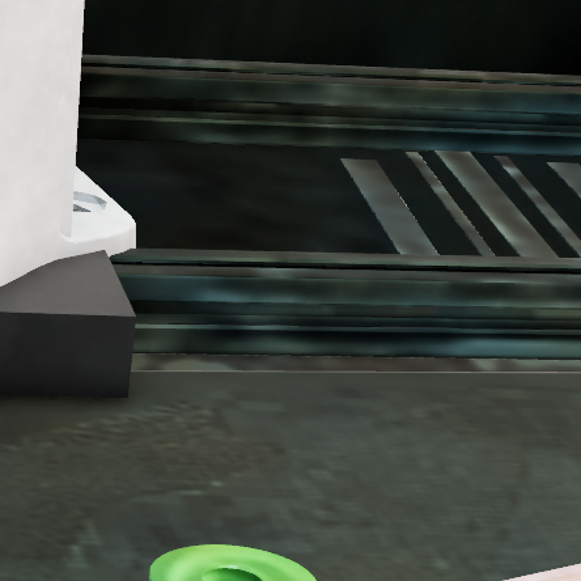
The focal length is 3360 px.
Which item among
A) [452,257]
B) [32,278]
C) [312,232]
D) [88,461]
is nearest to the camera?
[88,461]

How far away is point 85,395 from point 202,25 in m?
0.290

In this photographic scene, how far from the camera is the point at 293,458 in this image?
2.440ft

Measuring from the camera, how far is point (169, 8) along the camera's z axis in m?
1.031

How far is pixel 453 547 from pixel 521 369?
0.119 metres

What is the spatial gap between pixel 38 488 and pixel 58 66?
0.115 m

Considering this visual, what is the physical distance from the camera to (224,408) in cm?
76.8

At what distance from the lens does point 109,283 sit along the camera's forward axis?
778 mm

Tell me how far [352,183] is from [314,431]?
7.78 inches

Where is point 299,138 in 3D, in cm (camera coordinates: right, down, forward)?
(0.2, -4.4, 97.5)

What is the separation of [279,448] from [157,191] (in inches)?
7.34

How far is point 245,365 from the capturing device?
31.44 inches

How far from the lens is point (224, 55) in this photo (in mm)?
1035

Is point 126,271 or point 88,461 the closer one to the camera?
point 88,461

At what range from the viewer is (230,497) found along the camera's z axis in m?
0.718

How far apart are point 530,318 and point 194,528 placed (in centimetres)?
15.7

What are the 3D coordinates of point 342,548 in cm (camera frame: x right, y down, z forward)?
(1.1, 5.4, 69.9)

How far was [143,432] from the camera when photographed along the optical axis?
2.455 feet

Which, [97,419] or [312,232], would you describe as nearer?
[97,419]

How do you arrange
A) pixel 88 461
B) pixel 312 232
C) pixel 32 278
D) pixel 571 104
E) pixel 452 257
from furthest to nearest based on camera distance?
pixel 571 104
pixel 312 232
pixel 452 257
pixel 32 278
pixel 88 461

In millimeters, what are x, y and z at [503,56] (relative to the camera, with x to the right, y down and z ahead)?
(66, -73, 1047)

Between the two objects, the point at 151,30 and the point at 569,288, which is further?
the point at 151,30

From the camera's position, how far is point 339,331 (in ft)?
2.660
